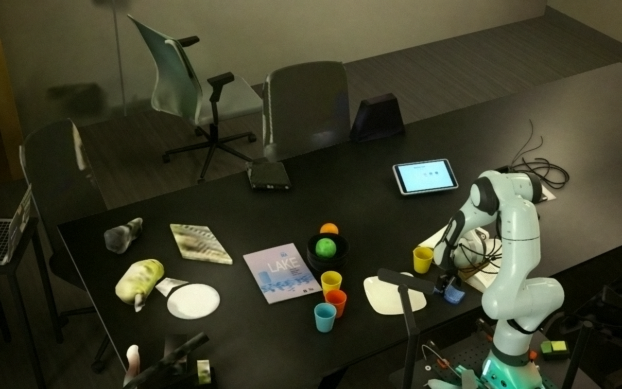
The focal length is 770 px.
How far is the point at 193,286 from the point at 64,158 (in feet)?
3.222

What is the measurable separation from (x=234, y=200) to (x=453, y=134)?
1.195m

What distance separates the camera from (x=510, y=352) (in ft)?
7.856

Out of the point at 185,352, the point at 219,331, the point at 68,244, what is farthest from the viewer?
the point at 68,244

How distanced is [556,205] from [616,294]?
0.478 metres

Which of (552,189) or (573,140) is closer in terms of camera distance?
(552,189)

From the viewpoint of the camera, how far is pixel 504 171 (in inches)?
143.15

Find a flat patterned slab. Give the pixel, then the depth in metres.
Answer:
(209, 247), 3.083 metres

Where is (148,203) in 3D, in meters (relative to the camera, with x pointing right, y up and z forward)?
(-0.700, -0.039, 3.335)

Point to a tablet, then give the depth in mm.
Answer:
(436, 175), 3466 mm

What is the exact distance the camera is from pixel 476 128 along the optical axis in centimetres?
390.8

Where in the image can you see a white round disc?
(205, 301)

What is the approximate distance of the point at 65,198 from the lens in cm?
348.5

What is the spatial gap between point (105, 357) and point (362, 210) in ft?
4.549

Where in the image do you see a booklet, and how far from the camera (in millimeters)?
(275, 279), 2951 millimeters

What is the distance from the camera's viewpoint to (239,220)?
128.15 inches

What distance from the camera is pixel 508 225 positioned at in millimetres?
2263

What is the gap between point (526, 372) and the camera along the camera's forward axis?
2414 mm

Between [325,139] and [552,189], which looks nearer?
[552,189]

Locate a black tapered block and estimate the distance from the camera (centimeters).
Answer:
[366, 124], 372.9 centimeters

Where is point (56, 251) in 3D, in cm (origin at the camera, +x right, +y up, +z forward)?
(-113.7, -25.5, 344.4)

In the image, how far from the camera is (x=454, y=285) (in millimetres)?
2964
